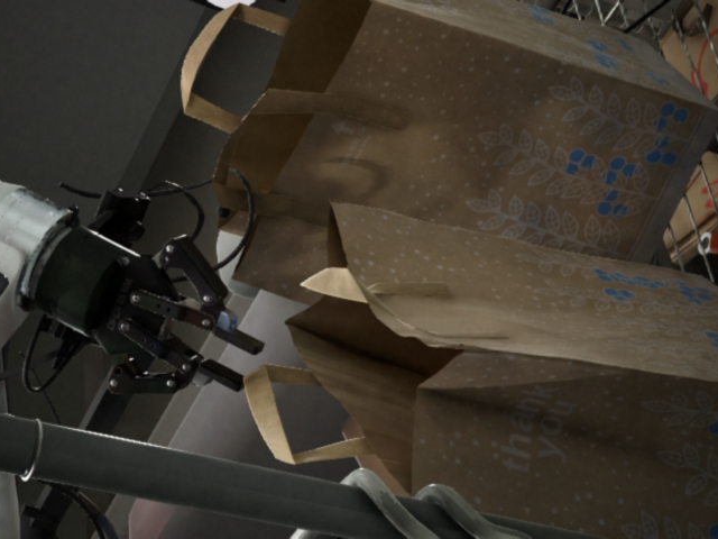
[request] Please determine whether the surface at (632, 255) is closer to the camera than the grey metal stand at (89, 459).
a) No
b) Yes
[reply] a)
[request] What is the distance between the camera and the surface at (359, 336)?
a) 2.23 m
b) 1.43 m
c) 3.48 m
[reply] b)
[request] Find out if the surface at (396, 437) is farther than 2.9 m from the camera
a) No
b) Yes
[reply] a)
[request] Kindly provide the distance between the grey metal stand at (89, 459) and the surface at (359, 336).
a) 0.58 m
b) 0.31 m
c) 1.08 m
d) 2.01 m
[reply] a)
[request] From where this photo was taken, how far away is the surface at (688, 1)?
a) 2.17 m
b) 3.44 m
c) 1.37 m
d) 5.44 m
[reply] a)
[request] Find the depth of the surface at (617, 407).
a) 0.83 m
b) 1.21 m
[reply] b)
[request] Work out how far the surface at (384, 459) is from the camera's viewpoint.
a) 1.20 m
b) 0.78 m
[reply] a)
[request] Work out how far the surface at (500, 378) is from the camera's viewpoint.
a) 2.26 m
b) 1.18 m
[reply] b)
